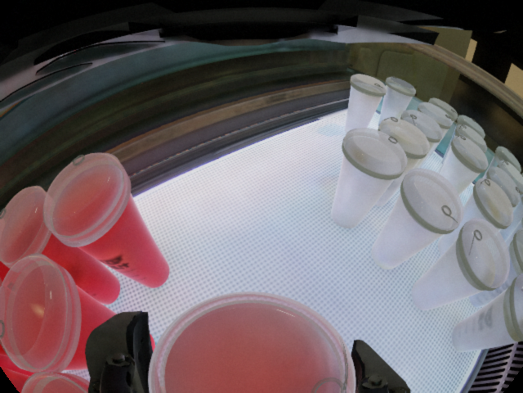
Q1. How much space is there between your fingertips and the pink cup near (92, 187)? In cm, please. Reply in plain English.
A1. The distance separating the pink cup near (92, 187) from the fingertips is 15.6 cm.

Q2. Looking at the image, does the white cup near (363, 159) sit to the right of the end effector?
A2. Yes

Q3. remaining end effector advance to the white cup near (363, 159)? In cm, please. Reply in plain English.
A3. Along the gripper's pointing direction, the white cup near (363, 159) lies ahead of the fingertips by 11.3 cm.

